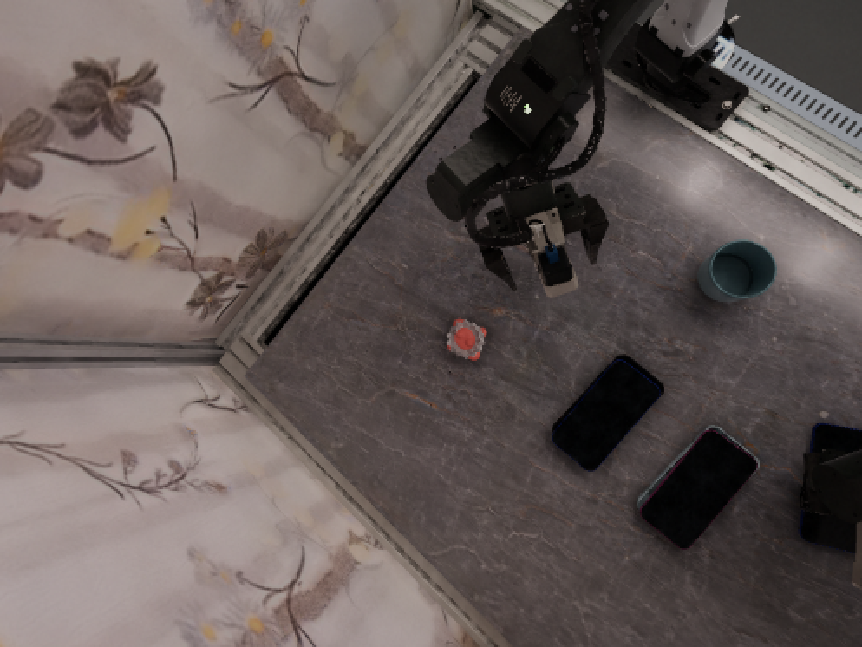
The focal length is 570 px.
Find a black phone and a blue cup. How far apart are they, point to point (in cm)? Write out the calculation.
Black phone: pixel (599, 436), depth ≈ 76.9 cm
Blue cup: pixel (739, 267), depth ≈ 75.8 cm
Offset in the image plane ≈ 29.0 cm
Depth offset = 76.9 − 75.8 = 1.1 cm
Total distance = √(offset in the image plane² + depth offset²) = √(29.0² + 1.1²) = 29.0 cm
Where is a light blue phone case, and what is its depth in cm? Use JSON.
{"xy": [668, 469], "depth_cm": 74.9}
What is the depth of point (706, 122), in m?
0.78
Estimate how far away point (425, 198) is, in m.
0.89
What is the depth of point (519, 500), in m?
0.81
